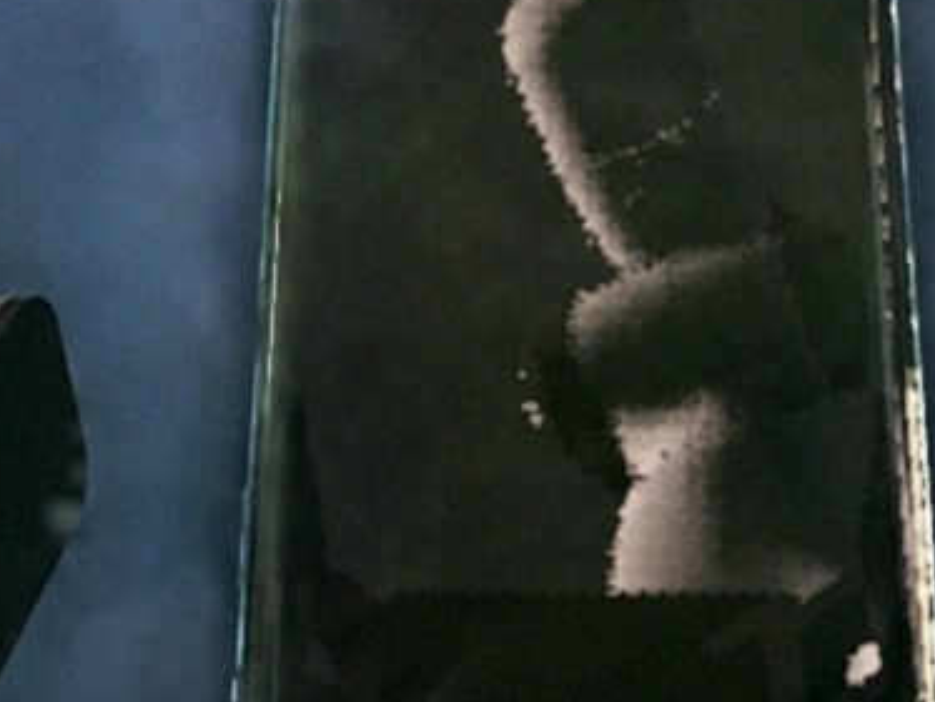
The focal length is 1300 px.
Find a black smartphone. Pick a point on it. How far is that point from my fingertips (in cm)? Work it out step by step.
Where the fingertips would meet: at (588, 347), depth ≈ 11.3 cm
Black smartphone: at (582, 470), depth ≈ 14.2 cm
Forward = object depth − fingertip depth = 14.2 − 11.3 = 2.9 cm
Right of the fingertips ≈ -0.1 cm
Down from the fingertips ≈ 1.8 cm
Distance = √(forward² + right² + down²) = √(2.9² + (-0.1)² + 1.8²) = 3.4 cm
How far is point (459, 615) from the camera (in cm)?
13.8
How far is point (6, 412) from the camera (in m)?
0.096
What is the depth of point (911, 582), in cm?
14.0
